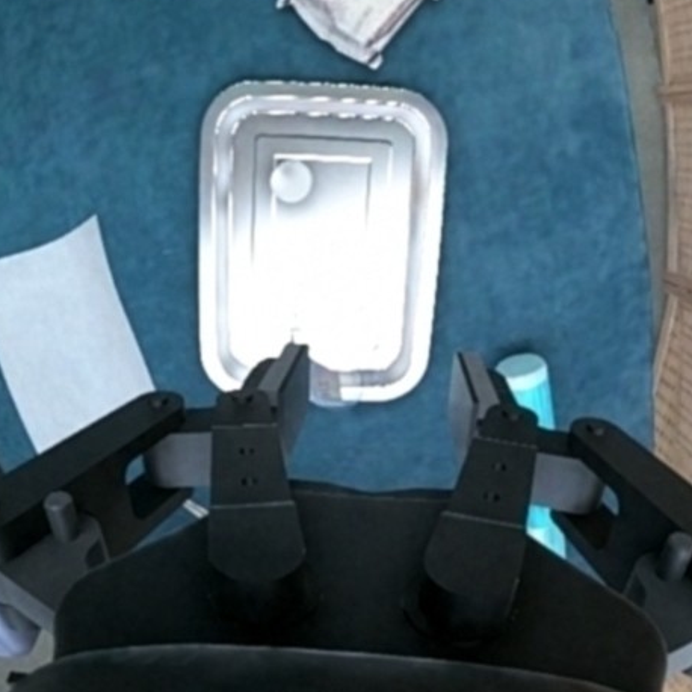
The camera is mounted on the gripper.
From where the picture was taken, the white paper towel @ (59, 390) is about 46.0 centimeters away.
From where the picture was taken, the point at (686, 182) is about 105.4 centimeters away.
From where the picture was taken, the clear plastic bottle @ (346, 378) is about 34.7 centimeters away.
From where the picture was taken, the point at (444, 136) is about 38.1 centimeters away.
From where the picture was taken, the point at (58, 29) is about 34.4 centimeters away.
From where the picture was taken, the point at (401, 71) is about 37.9 centimeters away.
